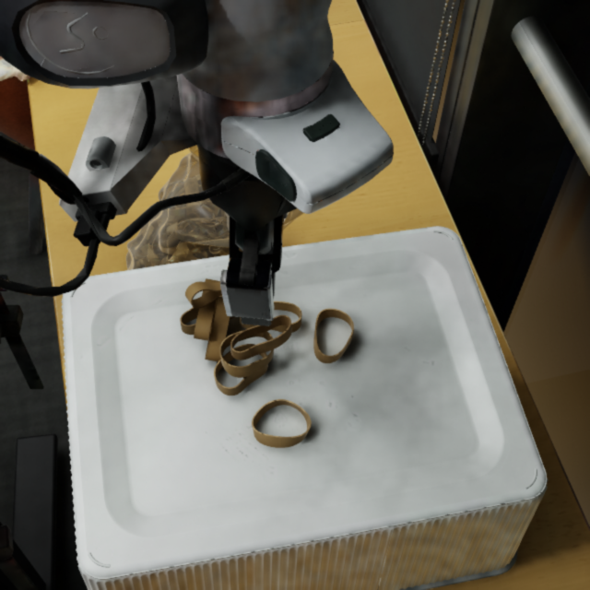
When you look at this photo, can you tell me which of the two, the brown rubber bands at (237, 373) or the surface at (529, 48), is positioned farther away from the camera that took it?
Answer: The surface at (529, 48).
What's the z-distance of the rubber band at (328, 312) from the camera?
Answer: 76.6 centimetres.
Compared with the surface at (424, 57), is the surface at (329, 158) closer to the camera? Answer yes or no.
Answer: Yes.
